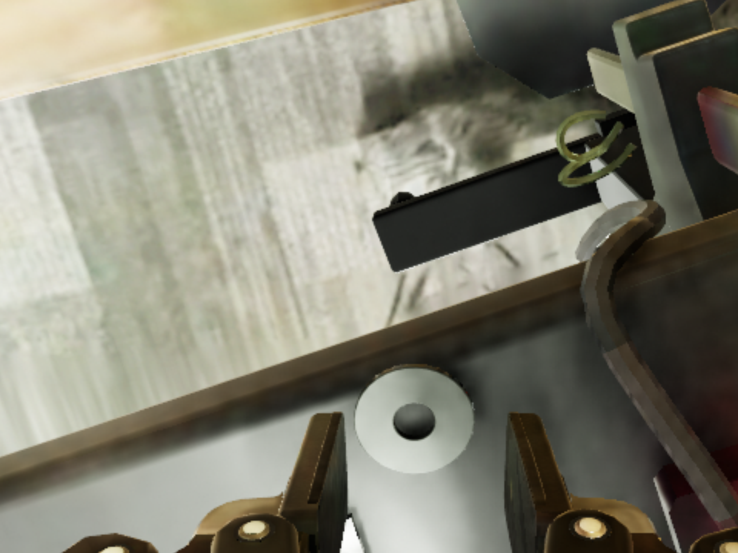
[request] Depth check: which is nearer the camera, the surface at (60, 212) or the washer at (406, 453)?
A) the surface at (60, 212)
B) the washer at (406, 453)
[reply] B
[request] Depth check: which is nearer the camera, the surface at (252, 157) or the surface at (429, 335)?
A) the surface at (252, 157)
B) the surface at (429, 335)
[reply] B
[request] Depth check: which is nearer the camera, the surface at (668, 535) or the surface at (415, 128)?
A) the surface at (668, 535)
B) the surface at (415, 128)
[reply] A
